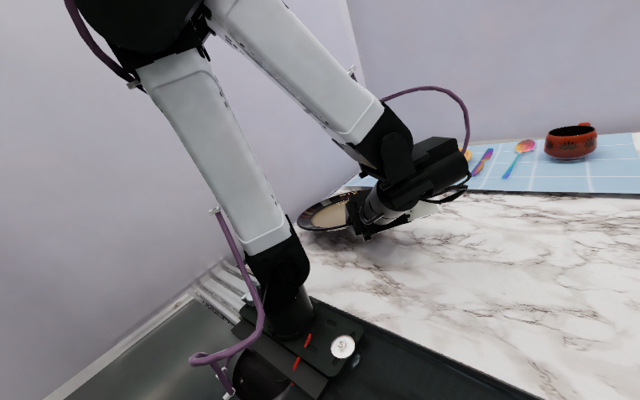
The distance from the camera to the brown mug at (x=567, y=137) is 20.4 inches.
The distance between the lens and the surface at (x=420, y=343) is 11.5 inches.
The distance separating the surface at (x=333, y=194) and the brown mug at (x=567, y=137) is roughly 21.5 inches.
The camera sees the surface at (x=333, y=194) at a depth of 30.1 inches.
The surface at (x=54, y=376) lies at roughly 15.3 inches from the camera.
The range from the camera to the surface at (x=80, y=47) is 15.7 inches.
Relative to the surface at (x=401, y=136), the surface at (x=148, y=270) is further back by 7.8 inches.
